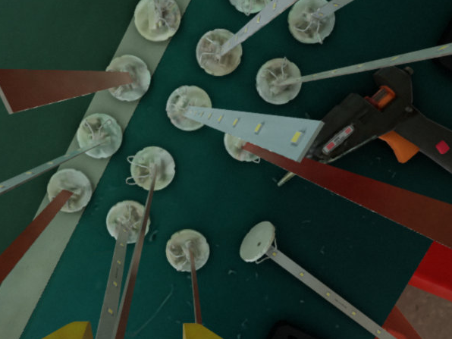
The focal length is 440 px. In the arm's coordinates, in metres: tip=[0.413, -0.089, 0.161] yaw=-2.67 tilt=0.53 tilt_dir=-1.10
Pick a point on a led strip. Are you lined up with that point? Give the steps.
Led strip: at (219, 51)
Where the gripper would land: (152, 183)
Offset right in the picture ≈ 0.055 m
Offset up in the picture ≈ 0.097 m
Picture right, in the arm's axes = (cos(yaw), sin(yaw)) = (cos(-2.67), sin(-2.67)) = (-0.891, -0.454)
Picture up, in the arm's axes = (-sin(yaw), cos(yaw)) = (0.454, -0.891)
Move = offset right × picture right + offset up × picture up = 0.055 × (-0.891, -0.454) + 0.097 × (0.454, -0.891) = (-0.005, -0.111) m
Target = tip + move = (0.413, -0.089) + (-0.005, -0.111) = (0.408, -0.200) m
Distance to move = √((-0.005)² + (-0.111)²) = 0.111 m
Lined up (within 0.02 m)? 0.111 ≥ 0.02, so no
